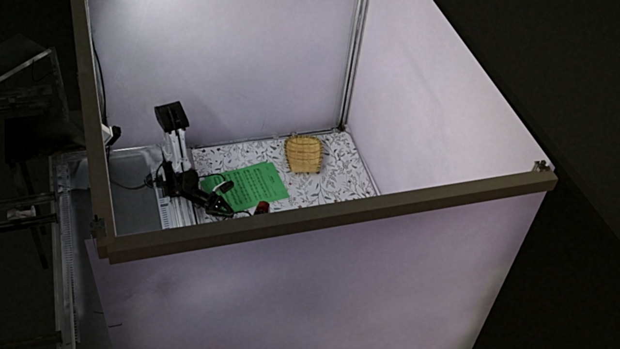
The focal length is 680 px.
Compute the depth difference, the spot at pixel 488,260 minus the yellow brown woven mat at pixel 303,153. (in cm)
About -106 centimetres

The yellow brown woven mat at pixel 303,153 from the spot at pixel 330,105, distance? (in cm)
About 26 centimetres

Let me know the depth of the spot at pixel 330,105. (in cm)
About 302 centimetres

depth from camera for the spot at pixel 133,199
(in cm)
About 267 centimetres

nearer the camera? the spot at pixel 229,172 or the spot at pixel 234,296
The spot at pixel 234,296

